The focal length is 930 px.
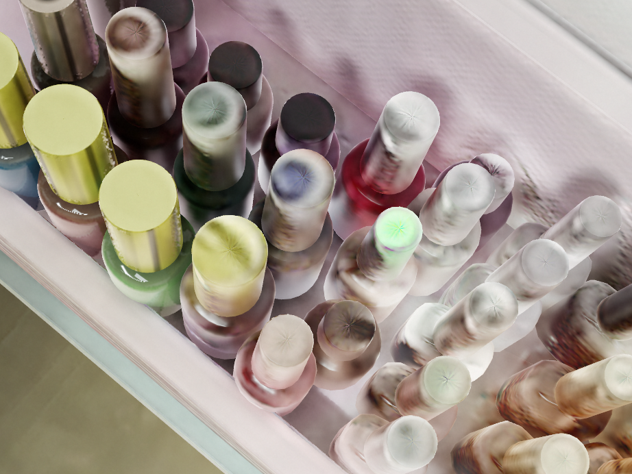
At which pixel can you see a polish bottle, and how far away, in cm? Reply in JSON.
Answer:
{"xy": [281, 363], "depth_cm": 23.3}

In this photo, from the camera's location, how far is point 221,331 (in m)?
0.27

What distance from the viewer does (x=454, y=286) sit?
299mm

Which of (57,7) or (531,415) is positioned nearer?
(57,7)

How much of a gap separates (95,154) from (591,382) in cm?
14.6

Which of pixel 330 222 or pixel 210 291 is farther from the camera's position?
pixel 330 222

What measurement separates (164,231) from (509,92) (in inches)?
4.24

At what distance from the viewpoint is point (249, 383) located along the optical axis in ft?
0.89

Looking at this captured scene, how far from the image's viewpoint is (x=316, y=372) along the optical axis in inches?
10.95

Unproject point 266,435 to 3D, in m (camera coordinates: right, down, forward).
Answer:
(-0.015, 0.061, 0.281)

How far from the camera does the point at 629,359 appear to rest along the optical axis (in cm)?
24.5

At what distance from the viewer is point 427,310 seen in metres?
0.28

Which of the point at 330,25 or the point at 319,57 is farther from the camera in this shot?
the point at 319,57

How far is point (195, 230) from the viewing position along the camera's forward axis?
30.7cm

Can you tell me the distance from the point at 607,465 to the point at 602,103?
0.11 m

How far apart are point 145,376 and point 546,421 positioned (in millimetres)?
254

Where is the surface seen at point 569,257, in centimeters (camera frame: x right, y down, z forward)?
(7.5, 0.6, 27.5)

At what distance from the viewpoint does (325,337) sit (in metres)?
0.27
